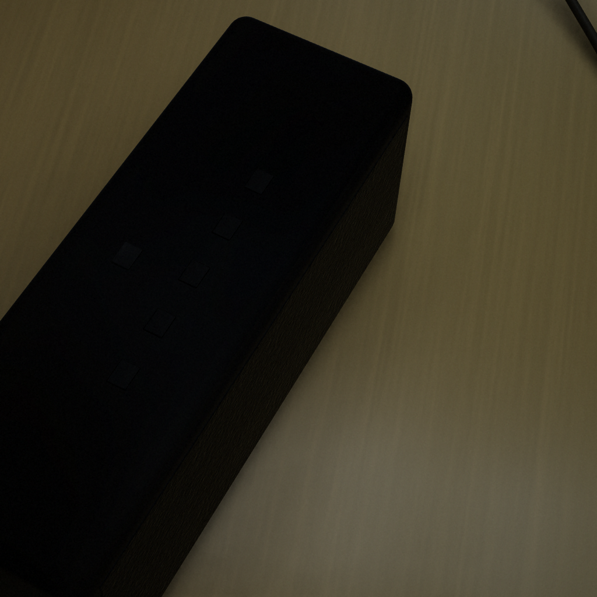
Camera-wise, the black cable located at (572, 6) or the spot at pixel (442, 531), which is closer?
The spot at pixel (442, 531), I think.
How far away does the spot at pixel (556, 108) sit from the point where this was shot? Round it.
About 52 cm.
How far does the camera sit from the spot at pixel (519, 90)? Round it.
Depth: 52 cm.
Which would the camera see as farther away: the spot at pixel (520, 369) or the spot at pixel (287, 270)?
The spot at pixel (520, 369) is farther.
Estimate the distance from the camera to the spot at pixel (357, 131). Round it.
Estimated at 42 cm.
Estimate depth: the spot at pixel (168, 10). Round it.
Depth: 54 cm.
